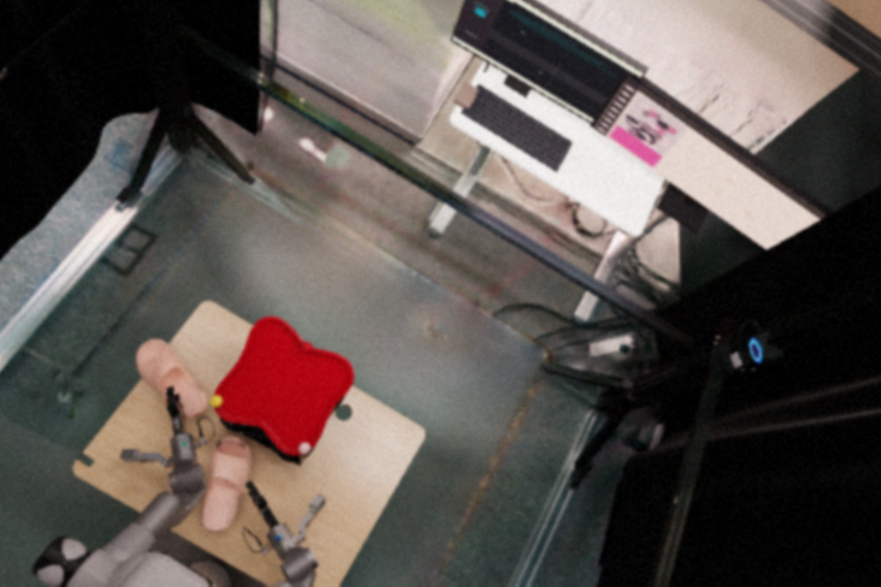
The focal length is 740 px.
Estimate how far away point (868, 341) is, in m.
2.13
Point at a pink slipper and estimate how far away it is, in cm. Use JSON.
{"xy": [227, 467], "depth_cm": 206.5}
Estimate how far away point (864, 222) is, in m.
2.17
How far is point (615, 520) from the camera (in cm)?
304.9
